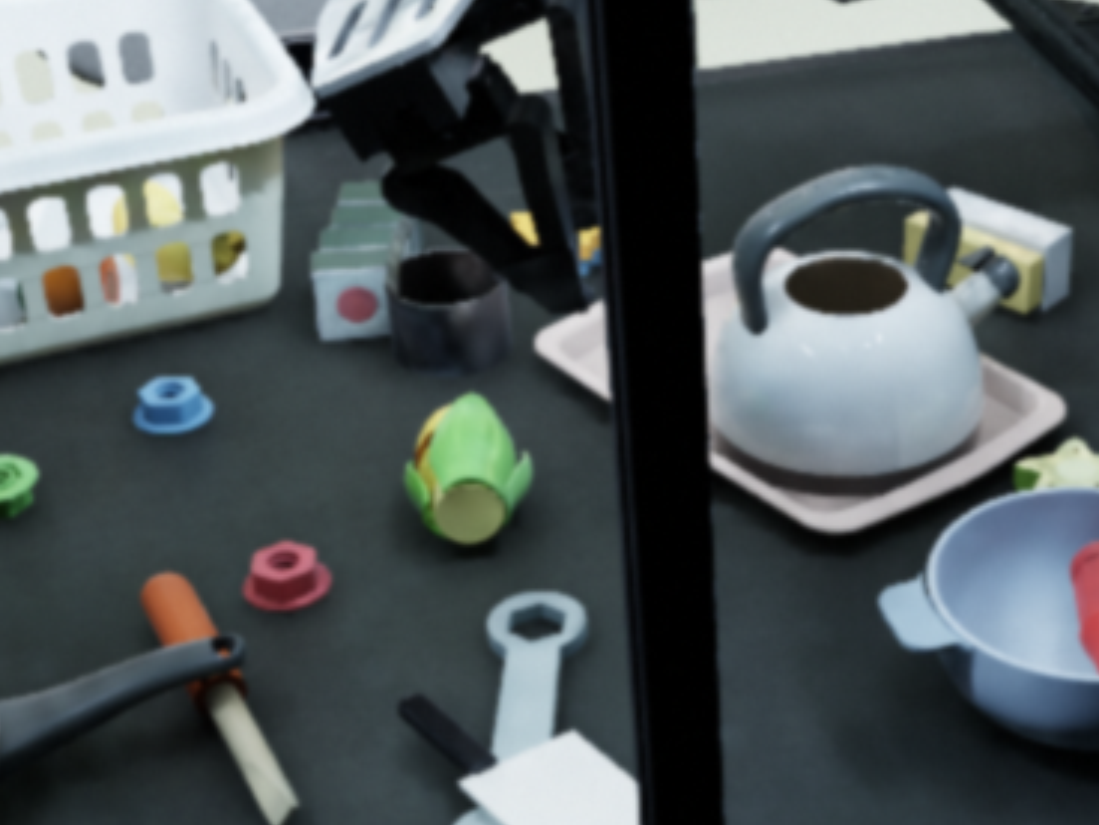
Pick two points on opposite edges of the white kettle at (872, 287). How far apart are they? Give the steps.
Actual size ≈ 14.0 cm
Edge pixels: (831, 495), (896, 167)
Apparent size = sqrt((896 - 831)^2 + (495 - 167)^2) = 334 px
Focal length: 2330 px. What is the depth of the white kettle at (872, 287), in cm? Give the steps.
Depth = focal length * actual size / apparent size = 2330 * 14.0 / 334 = 97.7 cm
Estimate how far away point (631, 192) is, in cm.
52.3
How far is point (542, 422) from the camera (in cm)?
103.6
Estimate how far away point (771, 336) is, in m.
0.98
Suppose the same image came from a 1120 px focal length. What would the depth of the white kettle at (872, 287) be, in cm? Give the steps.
Depth = focal length * actual size / apparent size = 1120 * 14.0 / 334 = 46.9 cm
